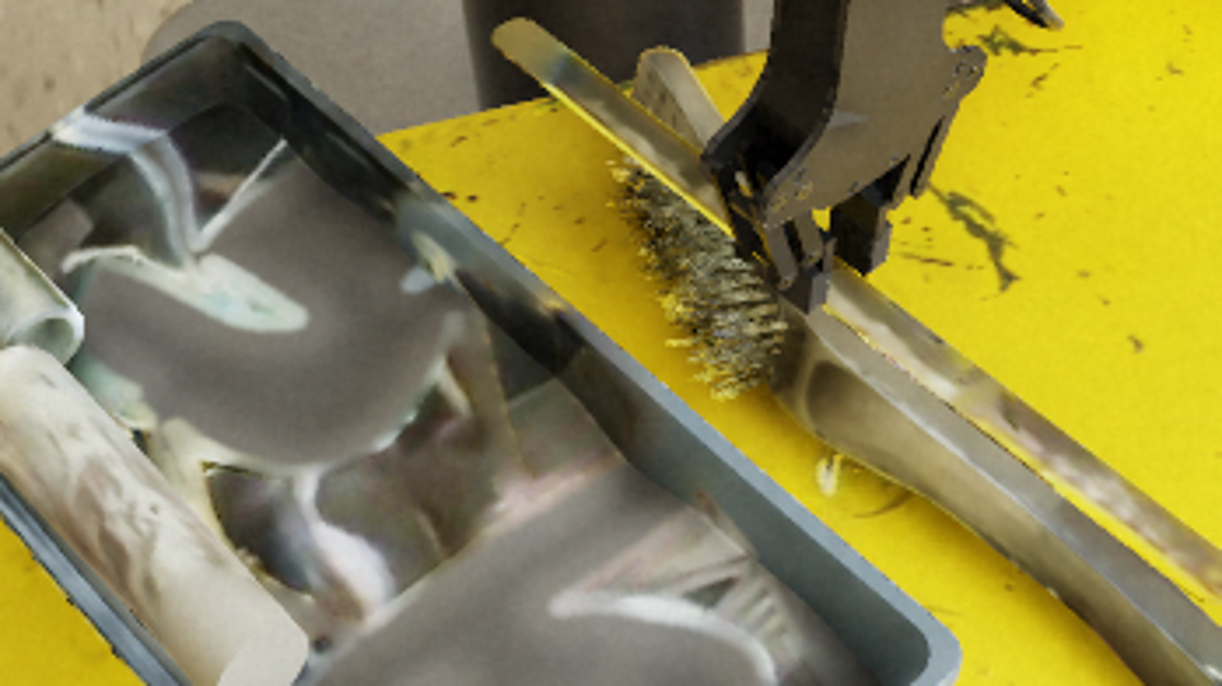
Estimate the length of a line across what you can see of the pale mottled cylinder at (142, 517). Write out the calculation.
Physical span ≈ 3.1 cm
Edges: (88, 566), (174, 489)
Span in the image = sqrt((174 - 88)^2 + (566 - 489)^2) = 115 px
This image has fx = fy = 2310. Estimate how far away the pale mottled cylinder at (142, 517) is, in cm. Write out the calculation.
Depth = focal length * physical span / span in the image = 2310 * 3.1 / 115 = 62.3 cm
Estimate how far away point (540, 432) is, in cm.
69.9
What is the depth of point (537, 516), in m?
0.681
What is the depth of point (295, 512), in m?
0.679
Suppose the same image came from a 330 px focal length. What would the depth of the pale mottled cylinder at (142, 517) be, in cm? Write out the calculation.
Depth = focal length * physical span / span in the image = 330 * 3.1 / 115 = 8.9 cm
